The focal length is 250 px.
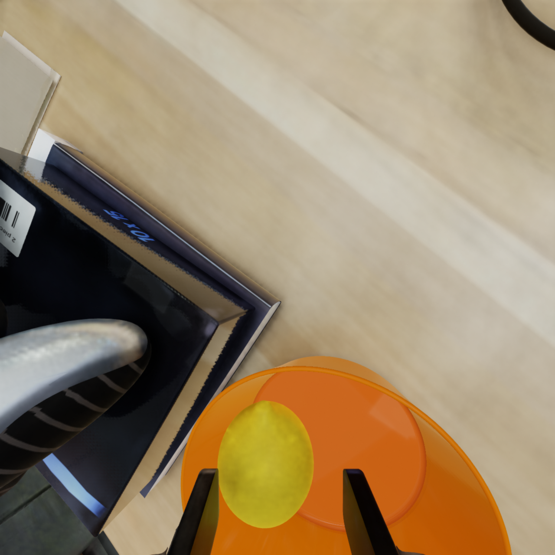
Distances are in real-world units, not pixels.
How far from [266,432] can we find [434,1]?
21.3 centimetres

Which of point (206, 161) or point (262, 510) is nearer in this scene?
point (262, 510)

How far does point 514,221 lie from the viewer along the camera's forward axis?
0.112 meters

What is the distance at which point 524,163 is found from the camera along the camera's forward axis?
0.110 meters

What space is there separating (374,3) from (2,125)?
0.948 feet

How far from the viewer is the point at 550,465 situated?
0.111m

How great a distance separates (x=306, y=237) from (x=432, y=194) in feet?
0.212

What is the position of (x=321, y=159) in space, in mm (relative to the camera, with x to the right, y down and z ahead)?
(24, -64, 136)

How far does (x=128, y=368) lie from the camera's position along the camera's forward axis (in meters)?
0.086

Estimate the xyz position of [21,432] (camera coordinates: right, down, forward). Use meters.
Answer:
(-0.071, 0.043, 0.069)

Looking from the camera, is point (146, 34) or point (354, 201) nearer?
point (354, 201)

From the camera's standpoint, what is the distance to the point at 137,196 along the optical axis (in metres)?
0.160

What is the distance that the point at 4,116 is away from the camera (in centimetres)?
20.6

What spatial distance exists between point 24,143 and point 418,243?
297 millimetres

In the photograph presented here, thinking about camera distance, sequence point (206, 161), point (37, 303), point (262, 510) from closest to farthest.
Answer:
point (262, 510) → point (37, 303) → point (206, 161)

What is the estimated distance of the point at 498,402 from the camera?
0.116 meters

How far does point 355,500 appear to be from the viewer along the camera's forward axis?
82 mm
